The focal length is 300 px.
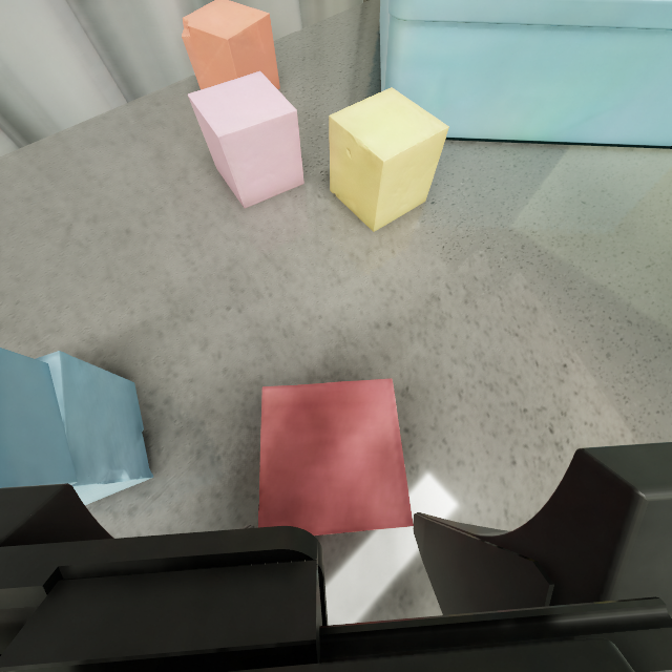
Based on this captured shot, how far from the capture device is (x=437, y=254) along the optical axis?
242mm

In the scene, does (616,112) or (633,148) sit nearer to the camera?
(616,112)

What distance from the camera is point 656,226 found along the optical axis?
0.838ft

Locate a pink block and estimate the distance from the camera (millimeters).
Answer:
(260, 138), 218 millimeters

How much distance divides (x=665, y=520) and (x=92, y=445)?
189 millimetres

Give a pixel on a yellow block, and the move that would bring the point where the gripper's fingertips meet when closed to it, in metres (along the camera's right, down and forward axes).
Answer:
[390, 165], offset (0.036, -0.202, 0.056)

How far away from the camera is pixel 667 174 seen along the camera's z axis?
280mm

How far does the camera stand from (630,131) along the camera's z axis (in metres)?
0.279

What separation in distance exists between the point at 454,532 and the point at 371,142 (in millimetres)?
217

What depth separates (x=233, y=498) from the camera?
0.172m

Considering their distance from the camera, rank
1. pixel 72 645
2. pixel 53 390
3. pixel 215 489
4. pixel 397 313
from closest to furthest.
pixel 72 645
pixel 53 390
pixel 215 489
pixel 397 313

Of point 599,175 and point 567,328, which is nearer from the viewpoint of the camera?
point 567,328

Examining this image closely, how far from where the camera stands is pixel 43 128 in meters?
0.315

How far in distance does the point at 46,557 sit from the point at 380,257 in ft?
0.765

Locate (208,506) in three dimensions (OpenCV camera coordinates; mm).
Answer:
(-72, 96, 171)

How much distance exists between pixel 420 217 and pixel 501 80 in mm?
124

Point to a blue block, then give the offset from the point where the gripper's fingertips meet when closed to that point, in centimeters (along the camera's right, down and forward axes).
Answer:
(113, 461), offset (-10.9, -2.8, 0.8)

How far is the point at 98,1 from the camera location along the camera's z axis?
27.7 cm

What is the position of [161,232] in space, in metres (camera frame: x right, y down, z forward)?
(-0.143, -0.085, 0.248)

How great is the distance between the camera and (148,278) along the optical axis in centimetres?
23.0
